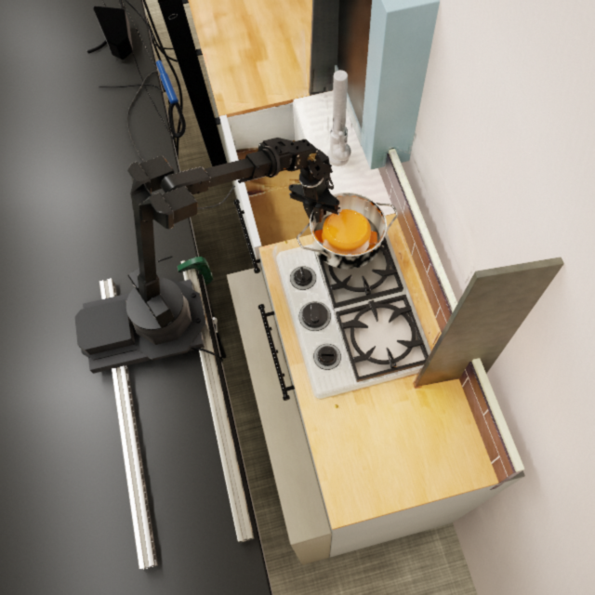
What's farther from the viewpoint: point 46,514 or point 140,18?
Answer:
Point 140,18 is farther.
Depth to the silver metal pot @ 347,198, please.
Answer:
Roughly 1.22 metres.
please estimate depth for point 147,585
Answer:
Maybe 1.06 metres.
Which one is closer to the lens, point 289,108 or point 230,423, in this image?
Answer:
Point 230,423 is the nearer one.
What's the camera depth reading for point 274,3?
Answer:
Point 274,3 sits about 1.60 metres away.
What is the direct line distance between the silver metal pot @ 347,198 and point 239,19?
Answer:
The distance is about 0.65 metres.
does point 239,19 sit further than 0.7 metres away from the lens
Answer:
yes
Compute the norm of the vector from point 46,514 to point 147,585.
Answer:
~0.22 metres
